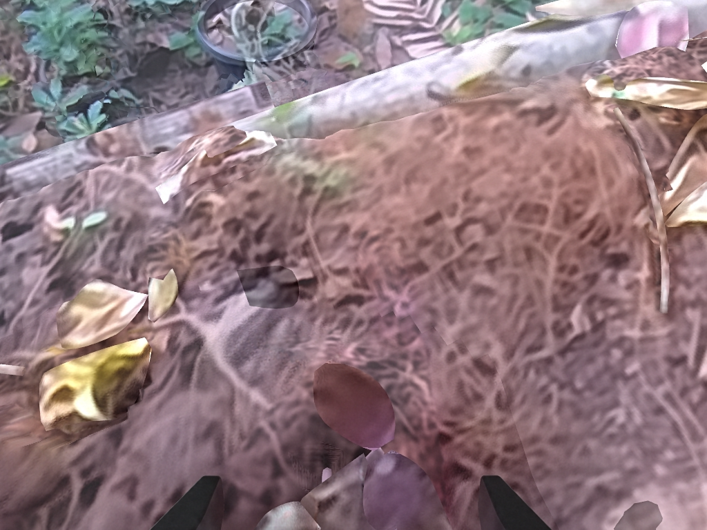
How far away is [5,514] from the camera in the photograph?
6.31 inches

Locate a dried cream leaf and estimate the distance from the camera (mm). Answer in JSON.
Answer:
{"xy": [110, 301], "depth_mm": 235}

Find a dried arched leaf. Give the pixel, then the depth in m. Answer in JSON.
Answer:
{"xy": [191, 175], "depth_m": 0.267}

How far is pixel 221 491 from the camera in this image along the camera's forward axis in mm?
129

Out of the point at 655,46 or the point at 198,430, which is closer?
the point at 198,430

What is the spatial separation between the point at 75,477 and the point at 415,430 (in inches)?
4.16

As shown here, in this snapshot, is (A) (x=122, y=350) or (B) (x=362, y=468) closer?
(B) (x=362, y=468)

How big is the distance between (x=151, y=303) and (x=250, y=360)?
68 millimetres

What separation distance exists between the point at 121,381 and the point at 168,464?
0.051 m

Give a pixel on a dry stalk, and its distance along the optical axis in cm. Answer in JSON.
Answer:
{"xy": [663, 238], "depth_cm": 23.5}

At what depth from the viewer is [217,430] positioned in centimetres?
16.8

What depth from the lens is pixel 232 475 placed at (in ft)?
0.510

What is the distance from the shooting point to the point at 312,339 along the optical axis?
216 mm

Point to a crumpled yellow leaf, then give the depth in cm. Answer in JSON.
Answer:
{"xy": [92, 381], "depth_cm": 20.0}

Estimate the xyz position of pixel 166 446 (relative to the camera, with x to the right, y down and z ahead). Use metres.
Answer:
(-0.056, 0.054, 0.167)

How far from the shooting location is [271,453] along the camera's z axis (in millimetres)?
156

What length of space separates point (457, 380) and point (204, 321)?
10.0 cm

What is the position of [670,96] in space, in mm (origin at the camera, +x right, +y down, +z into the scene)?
(156, -83, 276)

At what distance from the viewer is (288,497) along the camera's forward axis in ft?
0.503

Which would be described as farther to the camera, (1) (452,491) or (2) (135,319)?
(2) (135,319)

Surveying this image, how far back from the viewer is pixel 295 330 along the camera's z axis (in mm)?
226
